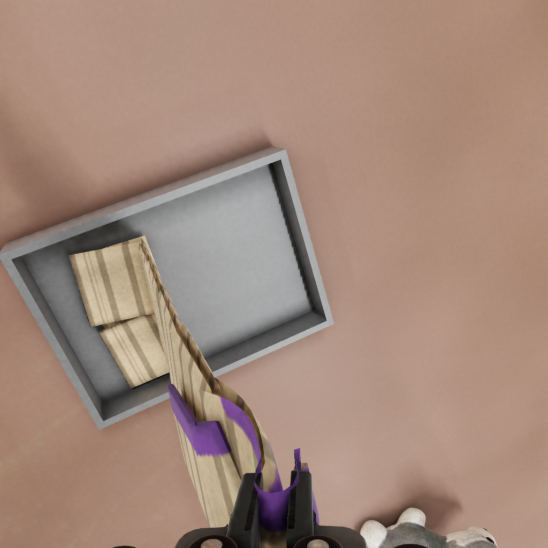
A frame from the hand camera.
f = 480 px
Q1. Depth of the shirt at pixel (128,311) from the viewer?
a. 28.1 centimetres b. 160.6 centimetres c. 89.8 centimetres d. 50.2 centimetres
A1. d.

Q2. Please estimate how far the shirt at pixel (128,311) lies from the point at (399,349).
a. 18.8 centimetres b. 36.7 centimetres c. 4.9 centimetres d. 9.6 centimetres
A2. b.

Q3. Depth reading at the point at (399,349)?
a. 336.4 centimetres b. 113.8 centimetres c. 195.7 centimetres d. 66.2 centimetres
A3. d.

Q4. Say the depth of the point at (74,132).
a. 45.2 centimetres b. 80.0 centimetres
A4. a.

